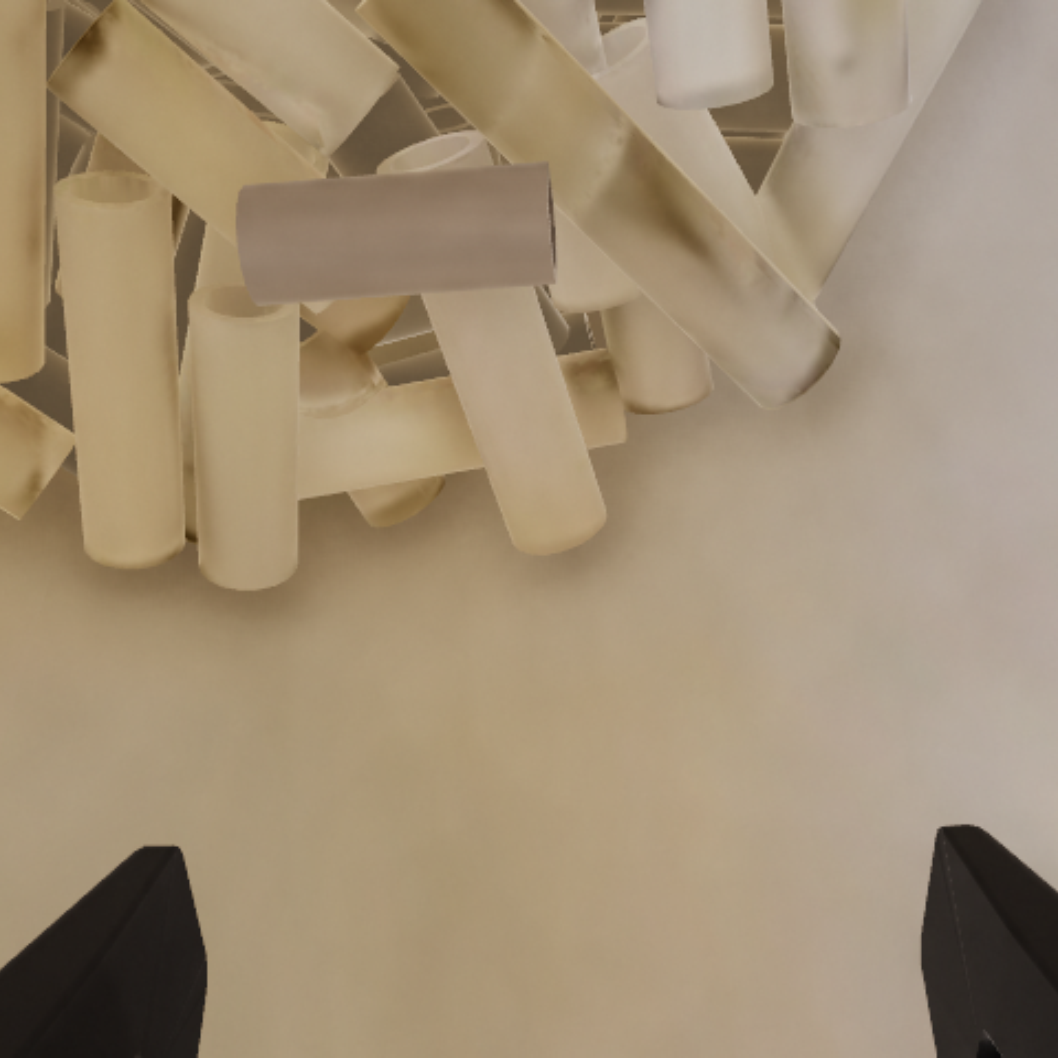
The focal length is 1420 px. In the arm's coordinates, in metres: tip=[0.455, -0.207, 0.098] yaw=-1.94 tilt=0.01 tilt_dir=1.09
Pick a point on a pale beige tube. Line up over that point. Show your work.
Pale beige tube: at (115, 305)
Going straight down, the gripper lands at: (566, 242)
Offset right in the image ≈ -0.069 m
Offset up in the image ≈ -0.002 m
Image right, in the arm's axes = (cos(yaw), sin(yaw)) = (cos(-1.94), sin(-1.94)) = (-0.361, -0.933)
Image up, in the arm's axes = (-sin(yaw), cos(yaw)) = (0.933, -0.361)
Move = offset right · image right + offset up · image up = -0.069 · (-0.361, -0.933) + (-0.002) · (0.933, -0.361) = (0.023, 0.065) m
Goal = tip + move = (0.455, -0.207) + (0.023, 0.065) = (0.478, -0.142) m
Length of the move = √(0.023² + 0.065²) = 0.069 m
Already lined up (within 0.02 m)? 0.069 ≥ 0.02, so no
